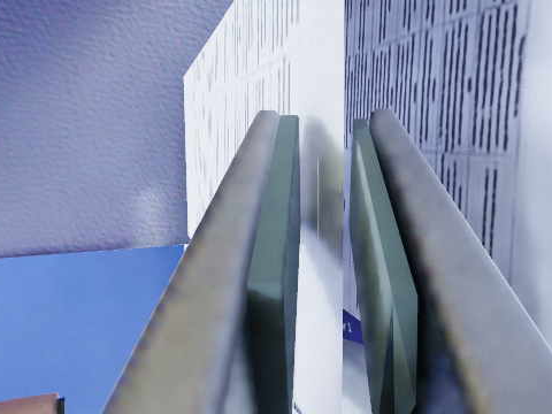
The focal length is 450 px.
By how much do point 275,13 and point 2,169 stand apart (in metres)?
0.232

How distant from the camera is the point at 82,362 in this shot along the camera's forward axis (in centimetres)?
66.8

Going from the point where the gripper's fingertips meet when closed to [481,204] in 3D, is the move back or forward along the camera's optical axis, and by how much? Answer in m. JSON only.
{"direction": "forward", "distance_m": 0.059}

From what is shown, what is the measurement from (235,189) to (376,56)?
0.157m

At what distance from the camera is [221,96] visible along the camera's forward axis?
15.6 centimetres

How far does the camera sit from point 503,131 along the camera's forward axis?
0.415 ft

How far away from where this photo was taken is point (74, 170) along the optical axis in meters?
0.277

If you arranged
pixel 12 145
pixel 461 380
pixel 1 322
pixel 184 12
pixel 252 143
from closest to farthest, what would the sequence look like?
1. pixel 461 380
2. pixel 252 143
3. pixel 12 145
4. pixel 184 12
5. pixel 1 322

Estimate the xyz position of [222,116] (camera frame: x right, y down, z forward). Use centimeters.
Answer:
(-1.8, -3.1, 15.5)

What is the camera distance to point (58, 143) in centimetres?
27.5

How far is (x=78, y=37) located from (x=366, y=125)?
0.889 feet

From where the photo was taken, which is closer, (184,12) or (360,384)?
(360,384)

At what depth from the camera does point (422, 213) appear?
4.3 centimetres

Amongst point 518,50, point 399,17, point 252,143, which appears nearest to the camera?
point 252,143

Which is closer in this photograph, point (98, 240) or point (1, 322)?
point (98, 240)

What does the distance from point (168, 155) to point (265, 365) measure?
271mm

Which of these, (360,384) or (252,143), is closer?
(252,143)

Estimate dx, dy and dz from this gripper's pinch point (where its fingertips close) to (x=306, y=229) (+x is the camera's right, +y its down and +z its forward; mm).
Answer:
(-3, 10, 4)

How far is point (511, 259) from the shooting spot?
12.7 centimetres

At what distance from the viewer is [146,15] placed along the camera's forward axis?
299mm

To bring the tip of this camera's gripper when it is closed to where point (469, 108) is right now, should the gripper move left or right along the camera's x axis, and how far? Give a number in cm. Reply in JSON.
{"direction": "right", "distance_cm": 5.3}

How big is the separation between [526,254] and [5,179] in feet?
0.880

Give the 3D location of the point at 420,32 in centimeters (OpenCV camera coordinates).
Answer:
(5.2, -6.3, 15.9)

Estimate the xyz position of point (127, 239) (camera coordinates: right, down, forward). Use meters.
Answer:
(-0.093, 0.021, 0.285)

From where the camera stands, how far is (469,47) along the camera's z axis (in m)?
0.137

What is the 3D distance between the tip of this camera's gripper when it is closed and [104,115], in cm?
24.4

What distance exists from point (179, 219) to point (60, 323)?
1.544ft
